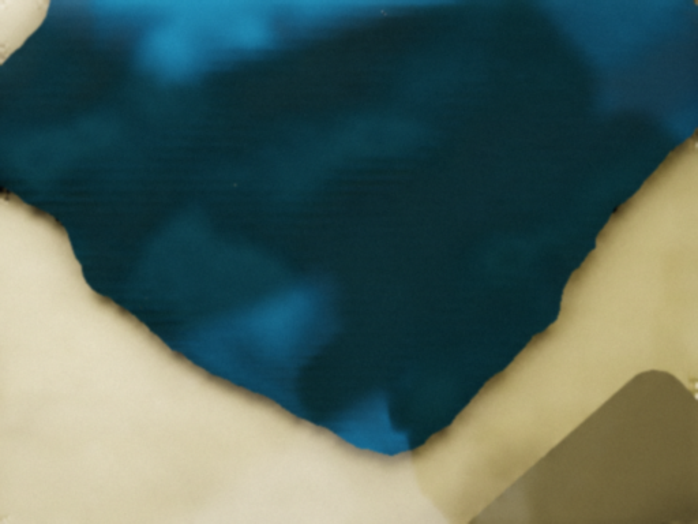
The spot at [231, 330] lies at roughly 56.8 centimetres from the camera.
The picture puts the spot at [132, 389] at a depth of 57.4 centimetres.
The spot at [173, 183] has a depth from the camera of 57.4 centimetres.
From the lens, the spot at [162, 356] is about 57.6 centimetres away.
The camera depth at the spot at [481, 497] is 57.4 centimetres.
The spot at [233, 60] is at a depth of 57.8 centimetres.
